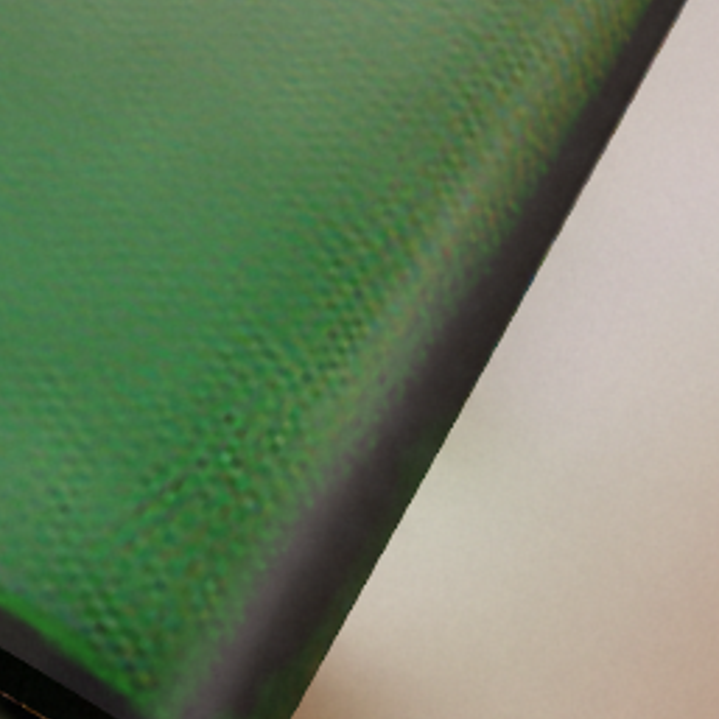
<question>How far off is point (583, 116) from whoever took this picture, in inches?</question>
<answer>12.7 in</answer>
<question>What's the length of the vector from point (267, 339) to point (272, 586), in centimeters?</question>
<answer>4.3 cm</answer>
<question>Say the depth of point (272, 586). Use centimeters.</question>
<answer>28.2 cm</answer>
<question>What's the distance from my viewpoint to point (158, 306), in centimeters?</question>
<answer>29.3 cm</answer>
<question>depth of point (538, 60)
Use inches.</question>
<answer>12.5 in</answer>
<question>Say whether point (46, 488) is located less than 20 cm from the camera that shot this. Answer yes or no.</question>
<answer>no</answer>
